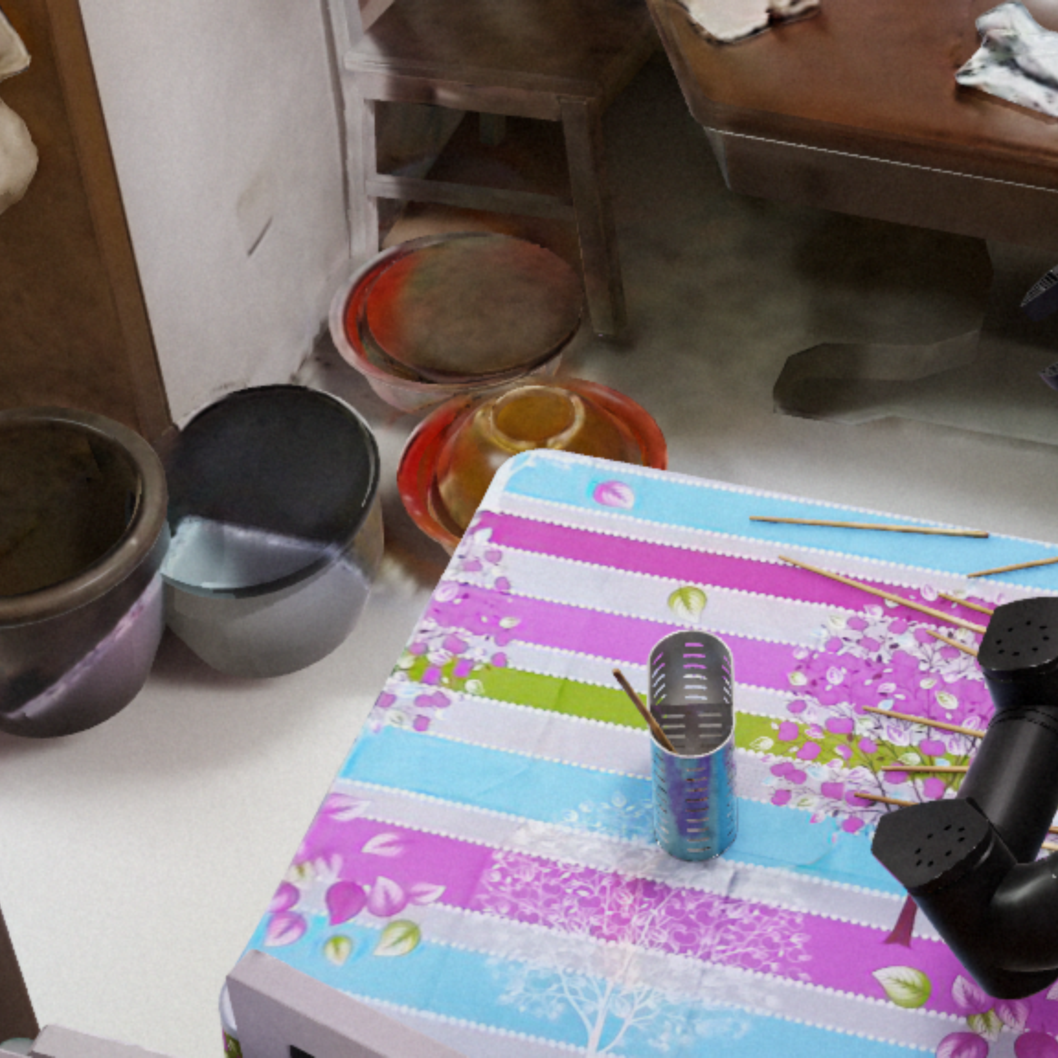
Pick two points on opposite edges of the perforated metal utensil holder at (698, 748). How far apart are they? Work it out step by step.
Real size ≈ 20.4 cm
Edge pixels: (688, 630), (695, 862)
Size in pixels = √((695 - 688)² + (862 - 630)²) = 232 px
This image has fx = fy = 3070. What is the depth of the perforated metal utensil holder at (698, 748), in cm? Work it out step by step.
Depth = focal length × real size / size in pixels = 3070 × 20.4 / 232 = 269.9 cm
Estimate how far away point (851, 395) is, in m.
4.112
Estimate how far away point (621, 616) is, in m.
2.915
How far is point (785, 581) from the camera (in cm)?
293.5
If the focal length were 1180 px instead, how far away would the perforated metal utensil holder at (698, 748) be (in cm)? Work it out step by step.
Depth = focal length × real size / size in pixels = 1180 × 20.4 / 232 = 103.8 cm
